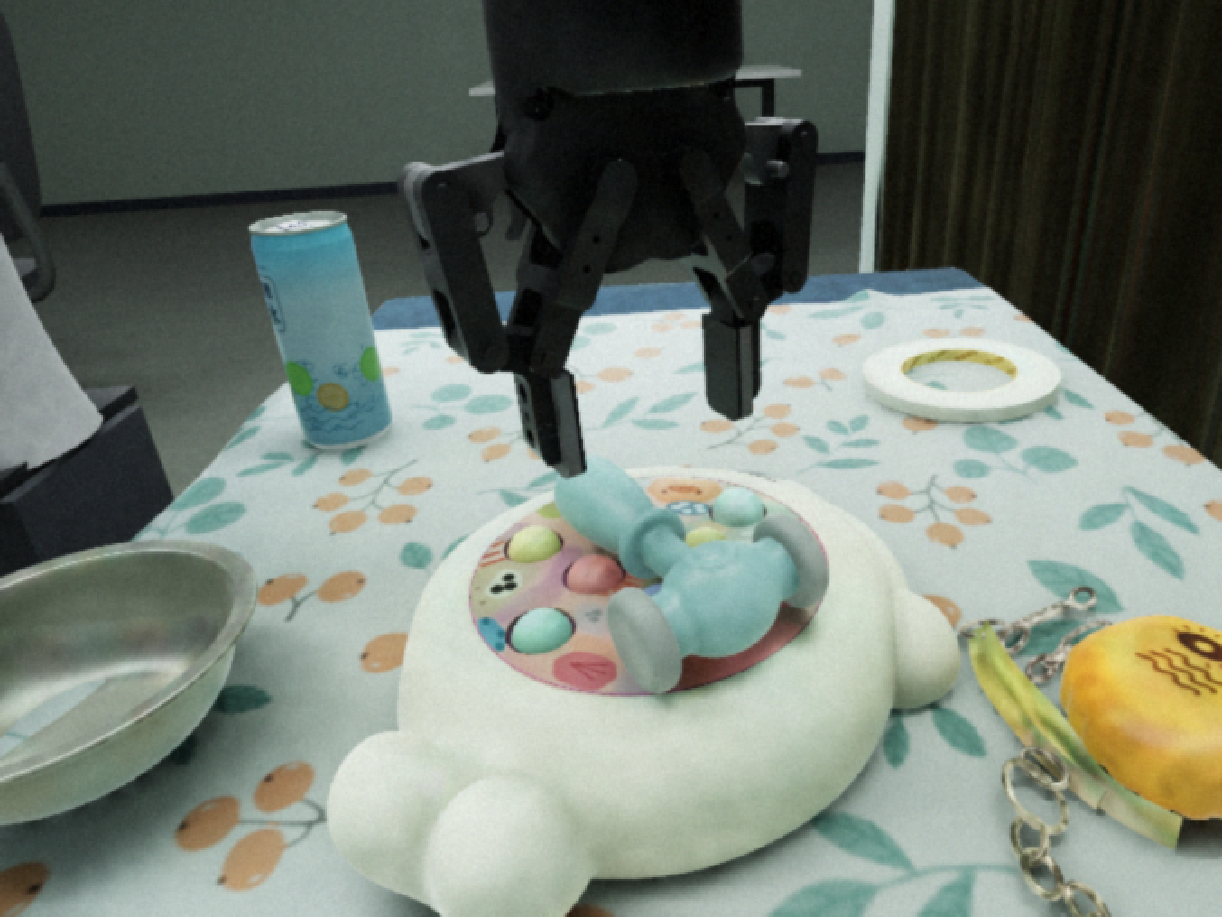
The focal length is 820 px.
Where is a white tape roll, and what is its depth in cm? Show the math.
Location: (921, 403)
Opposite edges: (861, 379), (1059, 379)
Size in pixels = 1059 - 861 = 198 px
Physical size ~ 13.1 cm
Depth = focal length * physical size / size in pixels = 820 * 13.1 / 198 = 54.3 cm
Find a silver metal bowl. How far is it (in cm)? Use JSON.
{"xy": [145, 632], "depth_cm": 35.8}
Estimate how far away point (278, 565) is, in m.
0.418
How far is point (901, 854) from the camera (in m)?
0.259
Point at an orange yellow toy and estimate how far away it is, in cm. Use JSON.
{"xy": [1210, 730], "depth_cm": 25.5}
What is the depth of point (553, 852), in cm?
21.8
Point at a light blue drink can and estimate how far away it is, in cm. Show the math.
Location: (300, 284)
Opposite edges: (295, 214), (353, 447)
Size in pixels = sqrt((353 - 295)**2 + (447 - 214)**2) = 240 px
Physical size ~ 14.9 cm
Depth = focal length * physical size / size in pixels = 820 * 14.9 / 240 = 50.9 cm
